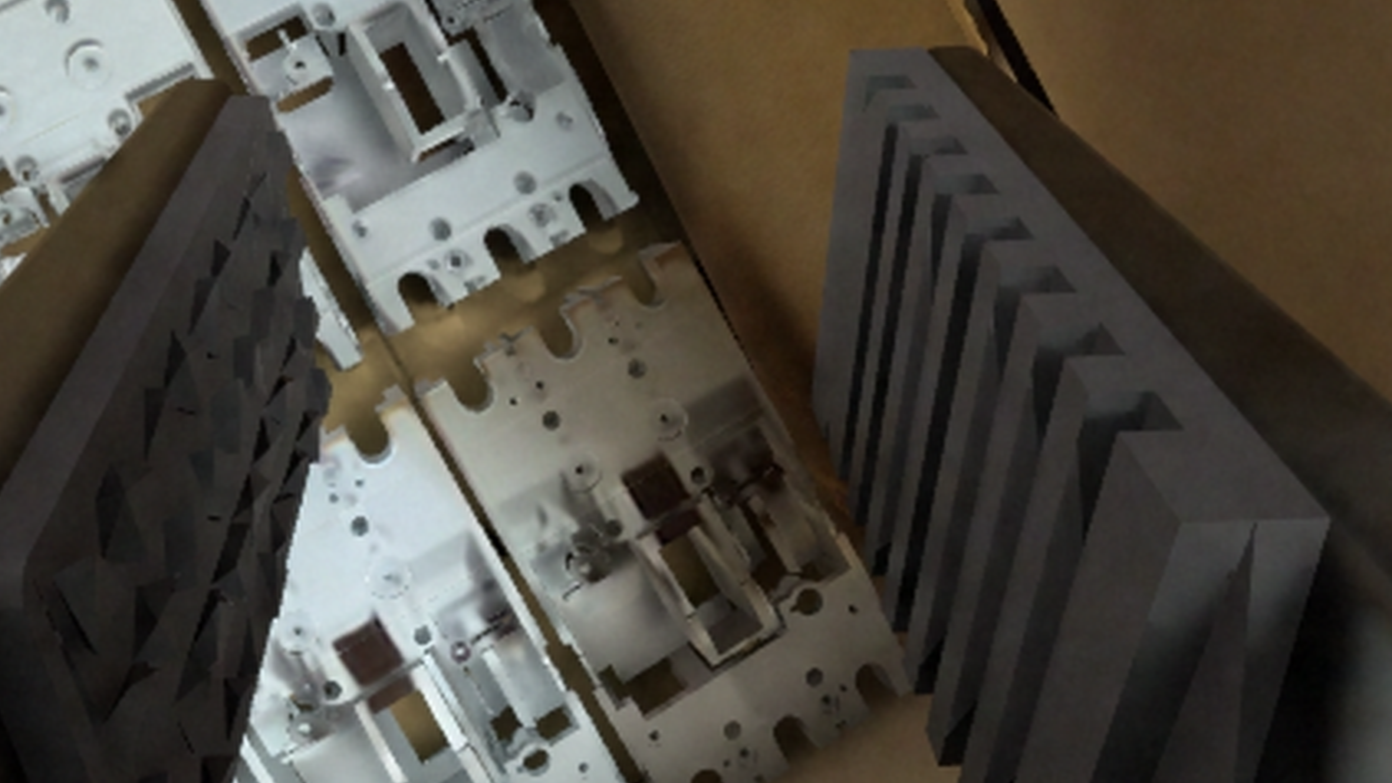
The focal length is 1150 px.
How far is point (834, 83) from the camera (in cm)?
20.3
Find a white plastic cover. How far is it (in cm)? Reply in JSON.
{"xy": [60, 113], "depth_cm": 27.9}
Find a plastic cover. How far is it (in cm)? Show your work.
Pixel: (663, 386)
Edge pixels: (568, 352), (786, 714)
Apparent size = √((786 − 568)² + (714 − 352)²) = 423 px
Real size ≈ 10.8 cm
Depth = focal length × real size ÷ apparent size = 1150 × 10.8 ÷ 423 = 29.4 cm
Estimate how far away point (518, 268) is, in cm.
32.4
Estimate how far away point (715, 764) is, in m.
0.290
